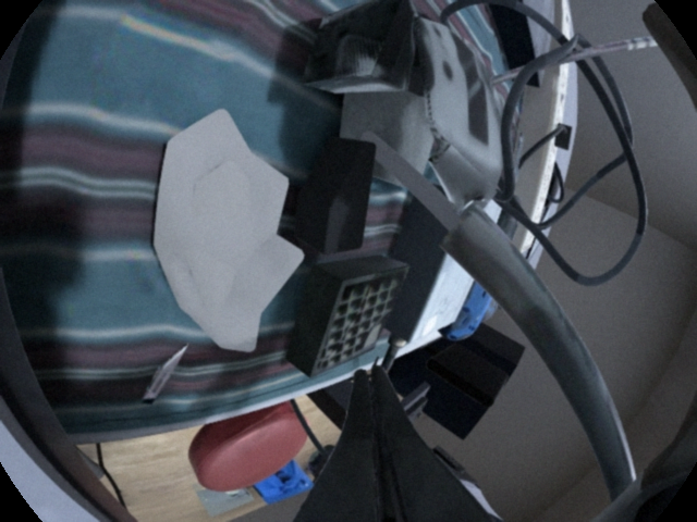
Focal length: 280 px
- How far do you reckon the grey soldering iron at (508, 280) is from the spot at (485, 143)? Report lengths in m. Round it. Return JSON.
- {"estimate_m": 0.05}
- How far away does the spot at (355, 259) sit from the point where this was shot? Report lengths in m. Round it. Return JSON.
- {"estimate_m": 0.15}
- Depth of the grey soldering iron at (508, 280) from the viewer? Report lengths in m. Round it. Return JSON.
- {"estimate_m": 0.08}
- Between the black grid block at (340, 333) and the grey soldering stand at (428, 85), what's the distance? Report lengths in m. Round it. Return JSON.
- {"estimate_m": 0.11}
